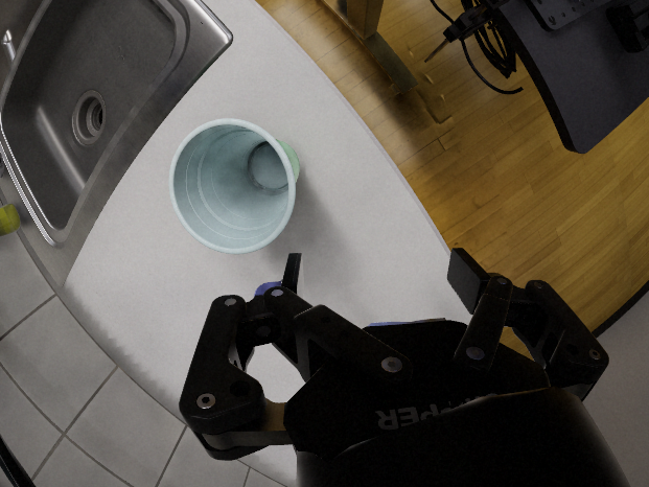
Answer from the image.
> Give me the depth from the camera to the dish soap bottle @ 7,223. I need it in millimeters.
316 millimeters
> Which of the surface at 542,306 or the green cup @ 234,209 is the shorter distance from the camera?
the surface at 542,306
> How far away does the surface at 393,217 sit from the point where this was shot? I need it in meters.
0.296 meters
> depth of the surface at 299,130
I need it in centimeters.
27.2 centimeters
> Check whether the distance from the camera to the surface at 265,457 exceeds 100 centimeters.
no
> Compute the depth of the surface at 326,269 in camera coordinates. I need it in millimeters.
326 millimeters
